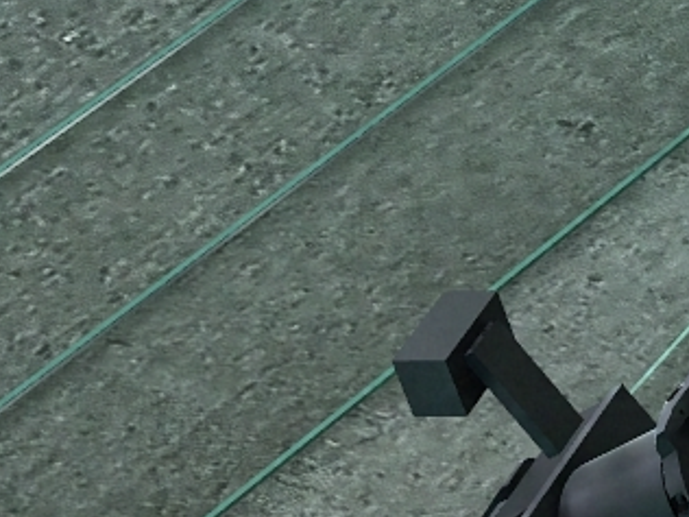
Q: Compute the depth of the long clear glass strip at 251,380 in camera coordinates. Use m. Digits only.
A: 1.94
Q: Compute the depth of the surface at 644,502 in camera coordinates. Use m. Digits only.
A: 1.68
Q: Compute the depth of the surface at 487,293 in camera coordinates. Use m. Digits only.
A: 1.71
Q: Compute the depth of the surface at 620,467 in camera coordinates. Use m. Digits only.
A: 1.69
